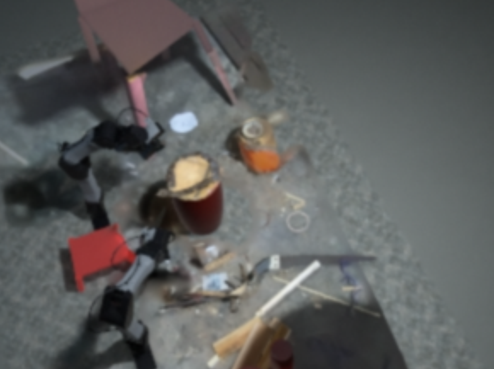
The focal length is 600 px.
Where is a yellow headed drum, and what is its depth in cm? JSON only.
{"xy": [201, 220], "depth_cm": 231.2}
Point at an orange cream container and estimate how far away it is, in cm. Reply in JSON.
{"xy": [263, 148], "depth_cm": 243.9}
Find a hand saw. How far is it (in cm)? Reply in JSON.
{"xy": [264, 264], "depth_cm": 236.3}
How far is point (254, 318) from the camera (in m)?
2.254
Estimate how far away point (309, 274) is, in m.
2.335
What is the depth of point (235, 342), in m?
2.218
